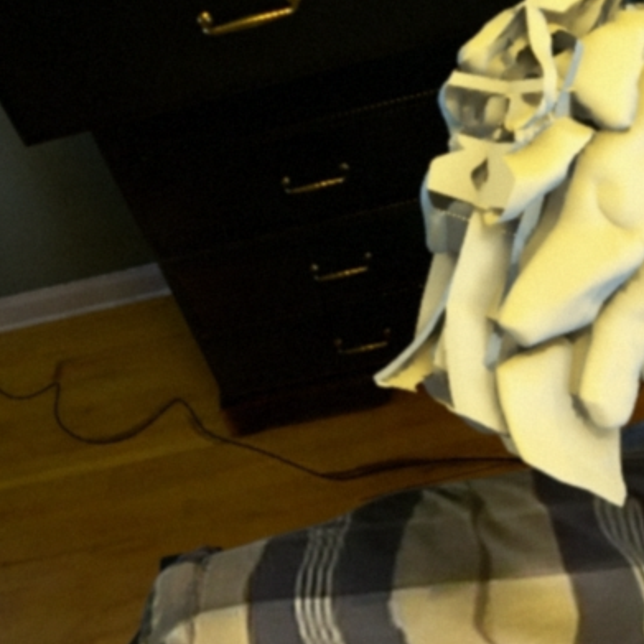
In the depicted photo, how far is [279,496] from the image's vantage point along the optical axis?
170.7cm

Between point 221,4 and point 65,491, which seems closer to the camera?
point 221,4

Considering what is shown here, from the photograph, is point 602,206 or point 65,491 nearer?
point 602,206

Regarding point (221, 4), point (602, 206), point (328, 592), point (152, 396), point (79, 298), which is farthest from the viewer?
point (79, 298)

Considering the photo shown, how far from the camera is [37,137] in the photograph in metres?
0.95

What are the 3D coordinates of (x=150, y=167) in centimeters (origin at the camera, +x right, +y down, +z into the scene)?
(-26.6, -24.0, 128.7)

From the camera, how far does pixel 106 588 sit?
5.442 ft

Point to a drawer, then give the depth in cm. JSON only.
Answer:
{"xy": [257, 353], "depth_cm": 163.6}

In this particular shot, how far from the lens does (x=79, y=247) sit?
205.2 cm

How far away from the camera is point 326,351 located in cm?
165.3

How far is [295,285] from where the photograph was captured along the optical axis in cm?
151.1

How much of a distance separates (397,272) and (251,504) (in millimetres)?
566

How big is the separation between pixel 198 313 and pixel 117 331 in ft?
2.11

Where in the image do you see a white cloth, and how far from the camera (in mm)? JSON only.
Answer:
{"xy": [544, 233], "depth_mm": 424}

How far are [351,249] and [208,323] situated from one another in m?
0.31

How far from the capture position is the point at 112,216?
198.9cm

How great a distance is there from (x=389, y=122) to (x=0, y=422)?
1252mm

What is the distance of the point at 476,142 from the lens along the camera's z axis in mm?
415

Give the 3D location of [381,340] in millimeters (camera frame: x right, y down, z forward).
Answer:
(115, 34, 1645)
